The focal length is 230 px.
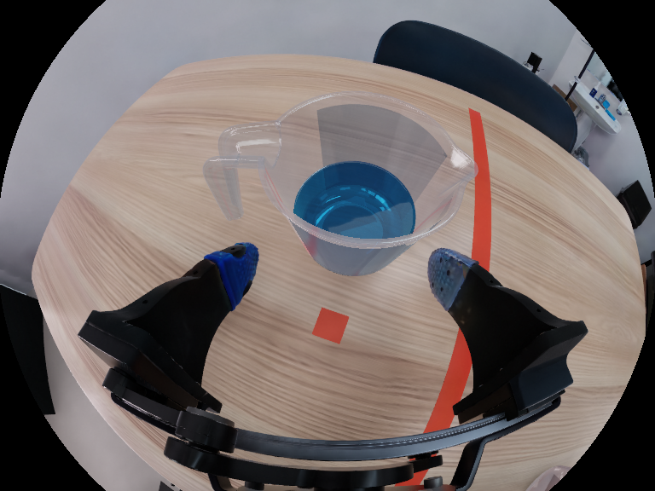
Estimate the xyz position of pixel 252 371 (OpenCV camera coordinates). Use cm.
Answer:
(-5.2, 8.6, 13.4)

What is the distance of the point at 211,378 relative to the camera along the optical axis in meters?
0.130

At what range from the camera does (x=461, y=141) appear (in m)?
0.215

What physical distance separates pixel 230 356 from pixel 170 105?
1.318 ft

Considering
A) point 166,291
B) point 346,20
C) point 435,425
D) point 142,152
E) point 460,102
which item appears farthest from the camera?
point 346,20

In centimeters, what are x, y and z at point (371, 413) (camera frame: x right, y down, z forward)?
(2.9, 11.2, 12.2)

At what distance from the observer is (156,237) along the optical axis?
17.5 cm

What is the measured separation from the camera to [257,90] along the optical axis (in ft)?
0.854

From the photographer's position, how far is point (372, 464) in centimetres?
10.5

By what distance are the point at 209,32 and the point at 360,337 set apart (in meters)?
0.968

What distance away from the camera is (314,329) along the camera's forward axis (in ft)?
0.476

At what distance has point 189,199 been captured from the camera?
18.9 centimetres

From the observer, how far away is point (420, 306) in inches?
5.86

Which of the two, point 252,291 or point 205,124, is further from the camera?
point 205,124

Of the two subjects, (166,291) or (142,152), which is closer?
(166,291)

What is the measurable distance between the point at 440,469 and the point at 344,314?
0.152 metres

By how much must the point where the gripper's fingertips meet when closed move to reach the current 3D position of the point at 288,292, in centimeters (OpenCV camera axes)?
(-3.7, 3.1, 3.3)

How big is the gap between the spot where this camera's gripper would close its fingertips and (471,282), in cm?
6.6

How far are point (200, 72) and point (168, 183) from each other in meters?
0.325

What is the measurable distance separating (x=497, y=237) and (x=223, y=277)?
0.215 meters

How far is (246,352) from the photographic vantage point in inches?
5.47

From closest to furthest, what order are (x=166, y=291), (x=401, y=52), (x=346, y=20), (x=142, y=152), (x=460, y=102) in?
(x=166, y=291) < (x=142, y=152) < (x=460, y=102) < (x=401, y=52) < (x=346, y=20)

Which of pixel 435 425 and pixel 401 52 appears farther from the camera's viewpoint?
pixel 401 52

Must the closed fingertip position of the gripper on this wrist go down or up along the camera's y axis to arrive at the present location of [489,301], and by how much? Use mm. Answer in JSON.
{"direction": "down", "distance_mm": 21}

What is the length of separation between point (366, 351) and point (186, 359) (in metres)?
0.110

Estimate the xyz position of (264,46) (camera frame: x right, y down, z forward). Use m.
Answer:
(-0.237, -0.752, 0.606)

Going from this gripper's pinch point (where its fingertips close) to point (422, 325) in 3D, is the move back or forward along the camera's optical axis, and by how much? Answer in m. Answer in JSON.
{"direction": "forward", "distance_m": 0.022}
